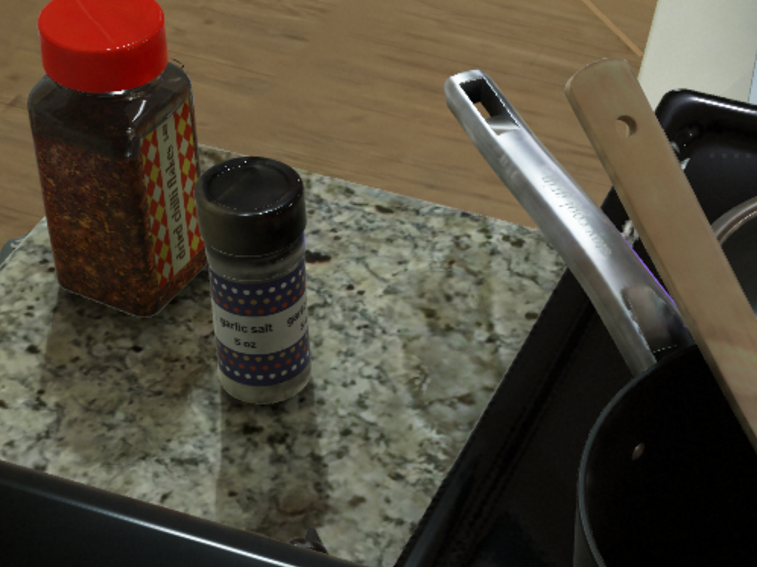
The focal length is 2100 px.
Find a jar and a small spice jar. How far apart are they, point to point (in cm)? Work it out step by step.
Jar: pixel (142, 155), depth ≈ 94.6 cm
Small spice jar: pixel (274, 285), depth ≈ 91.9 cm
Offset across the image ≈ 8.7 cm
Depth offset = 94.6 - 91.9 = 2.7 cm
Straight-line distance = √(offset across the image² + depth offset²) = √(8.7² + 2.7²) = 9.1 cm
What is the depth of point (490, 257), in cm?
105.3
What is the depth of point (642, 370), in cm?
75.8
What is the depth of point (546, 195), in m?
0.809
